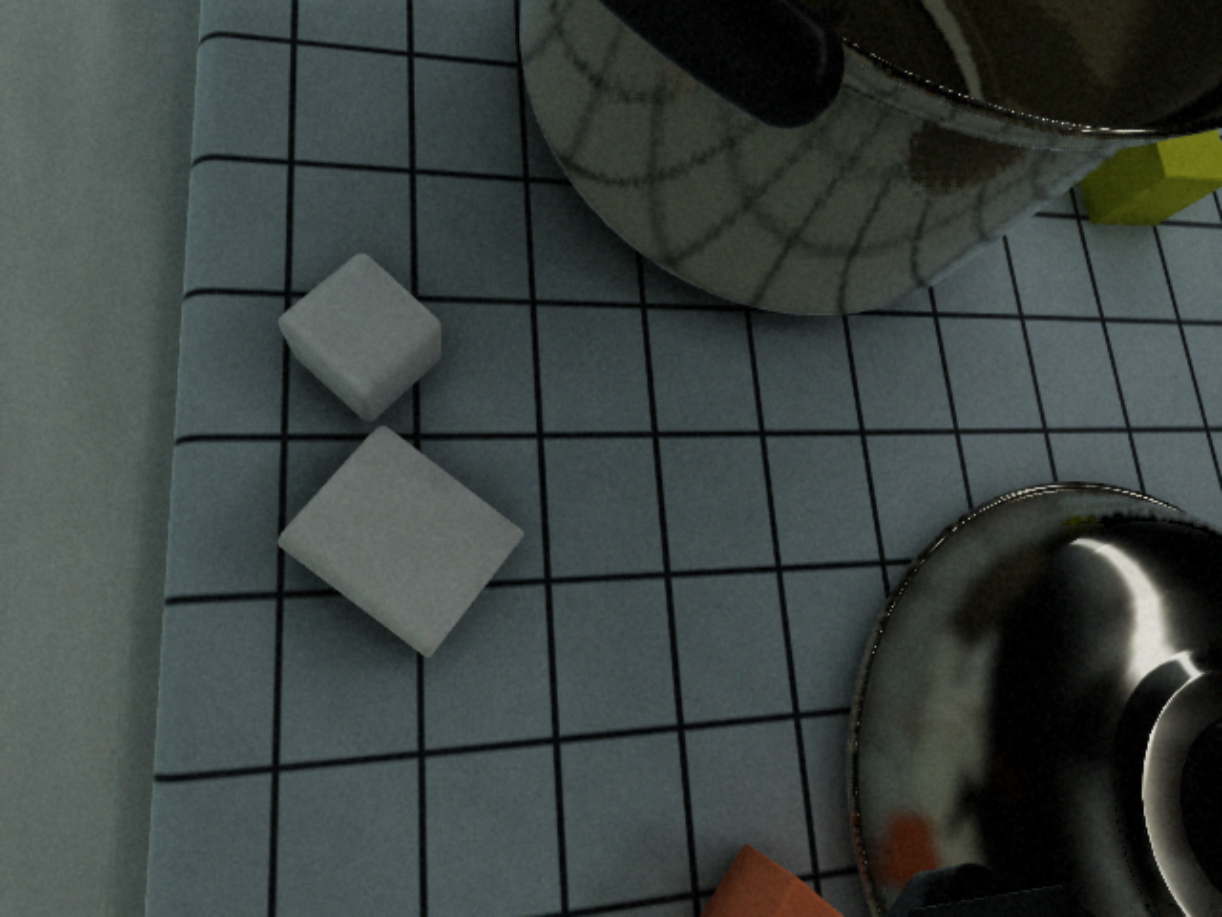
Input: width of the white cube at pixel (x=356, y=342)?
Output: 3.8 centimetres
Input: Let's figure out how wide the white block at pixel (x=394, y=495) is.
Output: 5.0 centimetres
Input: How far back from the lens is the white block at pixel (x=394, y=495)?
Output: 19.6 centimetres
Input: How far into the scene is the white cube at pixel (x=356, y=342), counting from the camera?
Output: 20.3 centimetres
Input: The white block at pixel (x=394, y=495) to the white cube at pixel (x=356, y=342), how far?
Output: 4.4 centimetres
